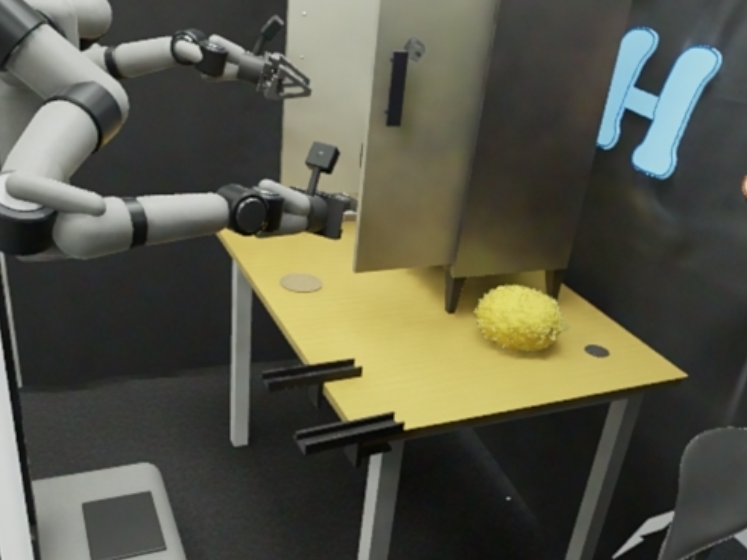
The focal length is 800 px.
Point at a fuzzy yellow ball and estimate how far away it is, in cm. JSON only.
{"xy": [506, 324], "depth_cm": 151.7}
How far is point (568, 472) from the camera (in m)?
2.111
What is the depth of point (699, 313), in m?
1.705
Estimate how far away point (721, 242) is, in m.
1.648
